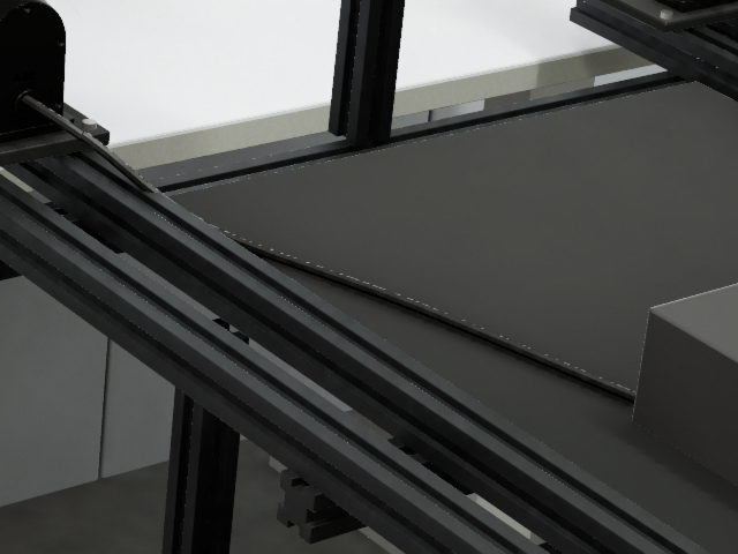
Find the distance between pixel column 401, row 247 and pixel column 156, row 230. [metres] Just the number.
Answer:
0.16
distance from camera to pixel column 27, row 494? [metres] Just the number.
Answer:
3.08
Which object, pixel column 156, row 230 or pixel column 128, row 154, has more distance to the camera?
Answer:
pixel column 128, row 154
